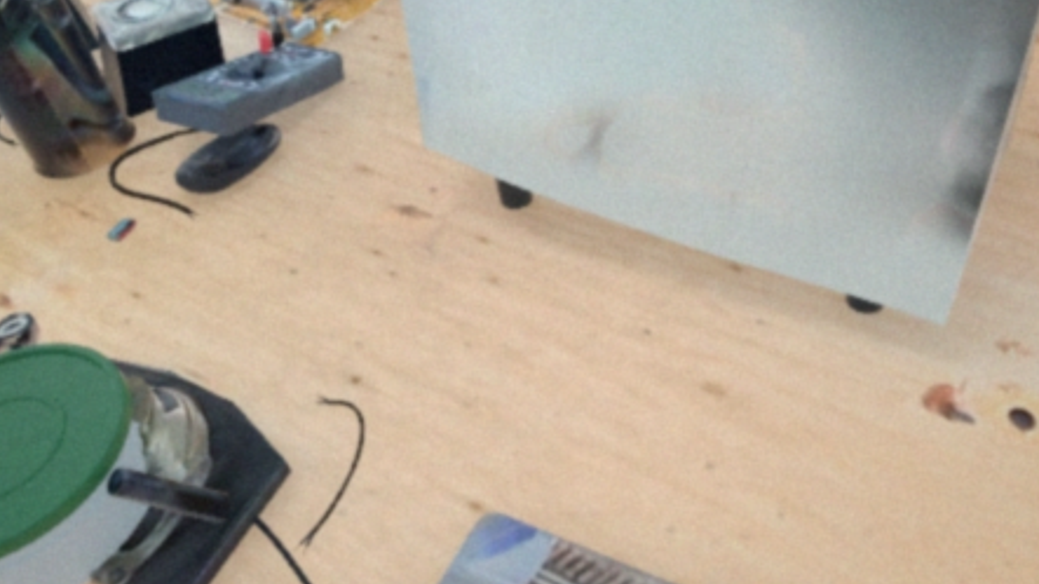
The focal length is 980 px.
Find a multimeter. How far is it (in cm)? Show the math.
Position in the image: (252, 97)
Opposite edges: (168, 121), (341, 55)
Apparent size = √((341 - 168)² + (121 - 55)²) = 185 px
Physical size ≈ 13.2 cm
Distance from the camera = focal length × physical size / apparent size = 980 × 13.2 / 185 = 69.9 cm
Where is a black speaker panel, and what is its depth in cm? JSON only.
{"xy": [174, 545], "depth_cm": 45.5}
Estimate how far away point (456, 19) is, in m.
0.520
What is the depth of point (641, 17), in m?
0.463
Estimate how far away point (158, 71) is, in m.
0.732
